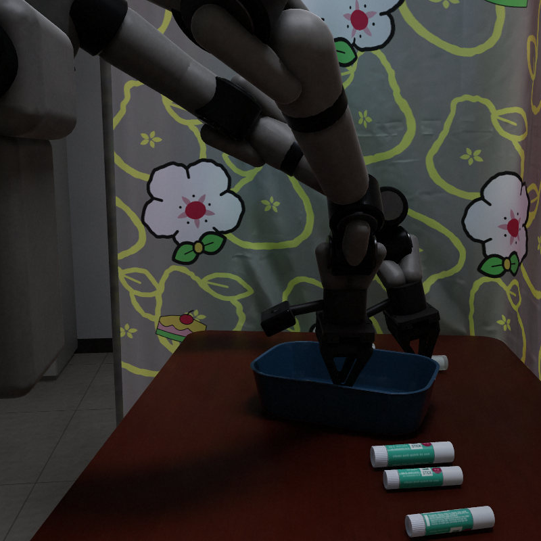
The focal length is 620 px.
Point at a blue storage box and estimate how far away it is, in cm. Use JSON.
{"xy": [393, 390], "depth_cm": 88.9}
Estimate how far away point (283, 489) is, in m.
0.637
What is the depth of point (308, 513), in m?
0.595
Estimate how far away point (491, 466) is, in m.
0.691
